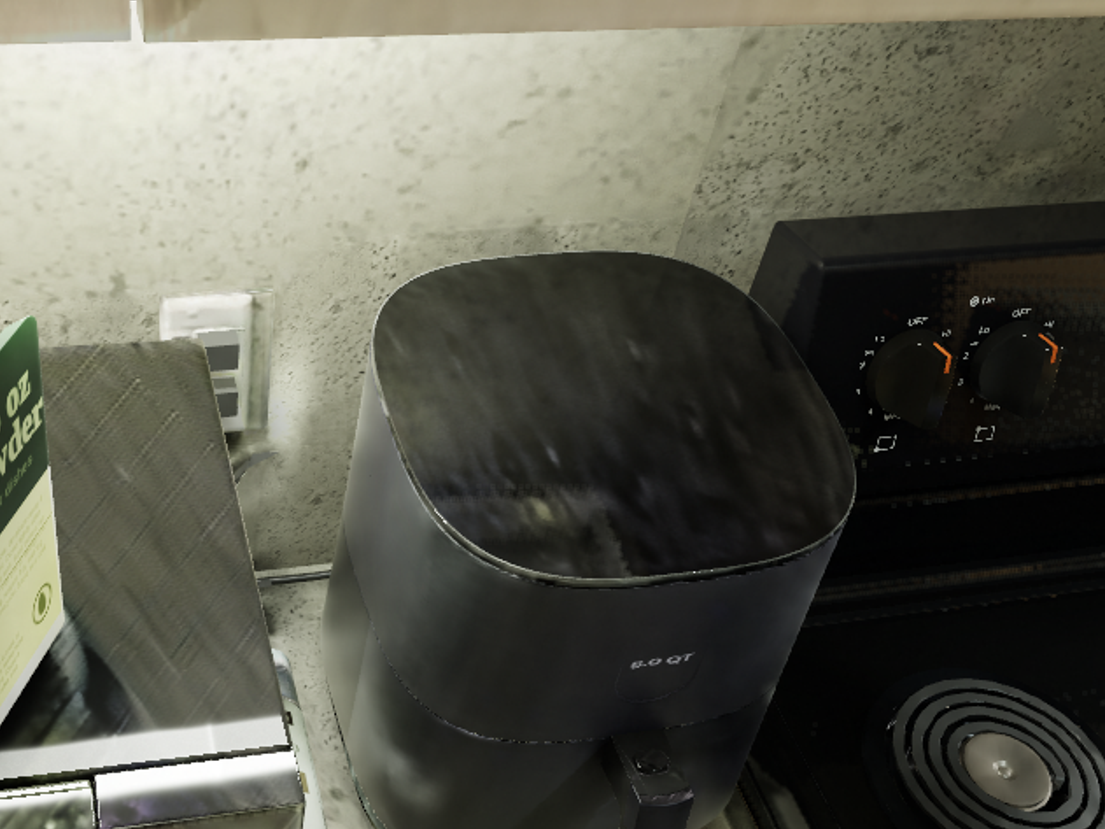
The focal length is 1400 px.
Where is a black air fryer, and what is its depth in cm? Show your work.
Location: (690, 482)
Endpoints: (347, 480), (785, 663)
Size in the image = √((785 − 347)² + (663 − 480)²) = 475 px
Actual size ≈ 27.5 cm
Distance = focal length × actual size / size in the image = 1400 × 27.5 / 475 = 81.1 cm
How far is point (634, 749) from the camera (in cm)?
79.5
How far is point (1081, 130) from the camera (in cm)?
92.5
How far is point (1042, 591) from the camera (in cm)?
104.5
